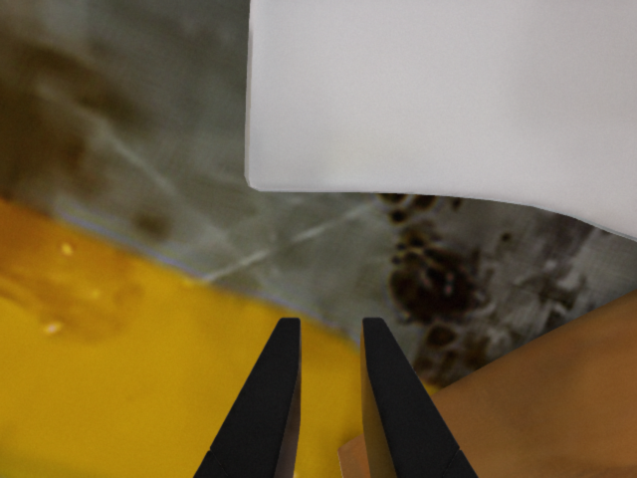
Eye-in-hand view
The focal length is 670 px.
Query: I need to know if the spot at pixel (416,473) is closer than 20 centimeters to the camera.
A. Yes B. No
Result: A
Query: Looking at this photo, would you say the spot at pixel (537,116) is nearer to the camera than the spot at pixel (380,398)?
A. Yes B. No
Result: B
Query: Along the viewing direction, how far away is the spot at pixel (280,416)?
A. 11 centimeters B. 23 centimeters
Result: A
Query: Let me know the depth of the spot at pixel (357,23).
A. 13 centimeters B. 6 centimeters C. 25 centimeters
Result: A
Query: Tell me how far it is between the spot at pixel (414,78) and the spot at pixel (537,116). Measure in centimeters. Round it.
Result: 3 centimeters.
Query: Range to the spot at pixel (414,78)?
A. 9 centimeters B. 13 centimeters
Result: B
